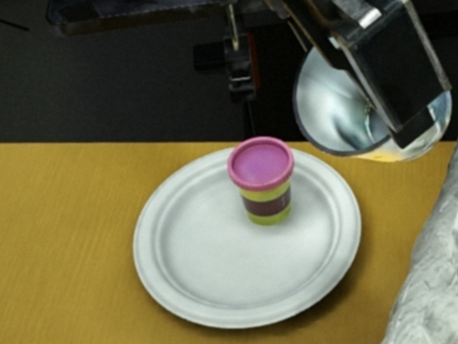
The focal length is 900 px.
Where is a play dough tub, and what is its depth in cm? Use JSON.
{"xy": [266, 204], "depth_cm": 68.6}
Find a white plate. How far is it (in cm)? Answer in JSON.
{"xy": [179, 258], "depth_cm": 69.1}
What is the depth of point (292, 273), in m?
0.671
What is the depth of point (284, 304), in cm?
63.2
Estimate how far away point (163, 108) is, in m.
1.916
